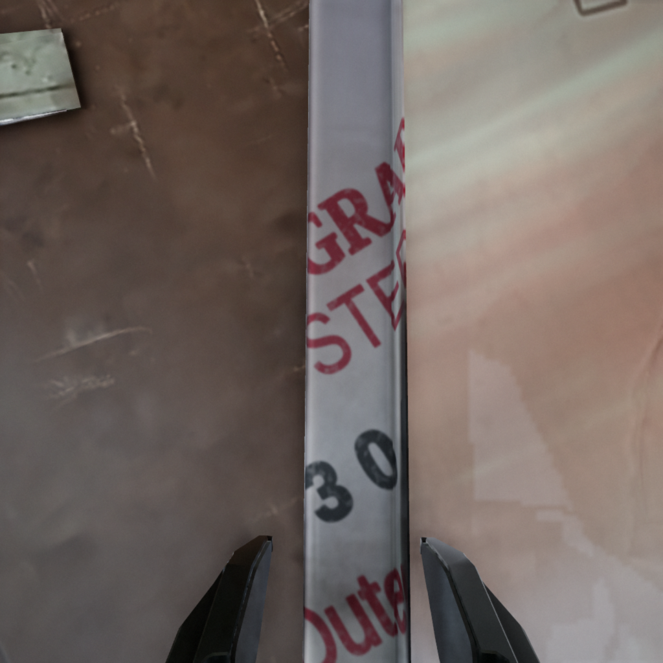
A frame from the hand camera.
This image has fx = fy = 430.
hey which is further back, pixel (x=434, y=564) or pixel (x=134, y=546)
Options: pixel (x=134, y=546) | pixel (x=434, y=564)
pixel (x=134, y=546)
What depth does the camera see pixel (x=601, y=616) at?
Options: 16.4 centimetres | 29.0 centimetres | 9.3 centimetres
16.4 centimetres
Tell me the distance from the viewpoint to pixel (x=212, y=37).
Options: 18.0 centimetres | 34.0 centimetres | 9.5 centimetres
18.0 centimetres
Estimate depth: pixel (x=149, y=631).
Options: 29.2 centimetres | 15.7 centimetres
15.7 centimetres
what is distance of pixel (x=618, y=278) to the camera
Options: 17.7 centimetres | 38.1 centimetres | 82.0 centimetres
17.7 centimetres
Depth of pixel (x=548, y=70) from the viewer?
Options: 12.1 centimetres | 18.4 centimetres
18.4 centimetres
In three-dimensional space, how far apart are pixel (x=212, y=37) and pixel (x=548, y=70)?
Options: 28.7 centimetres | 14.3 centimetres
14.3 centimetres
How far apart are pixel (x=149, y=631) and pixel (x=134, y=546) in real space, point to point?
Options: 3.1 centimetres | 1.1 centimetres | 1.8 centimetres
3.1 centimetres
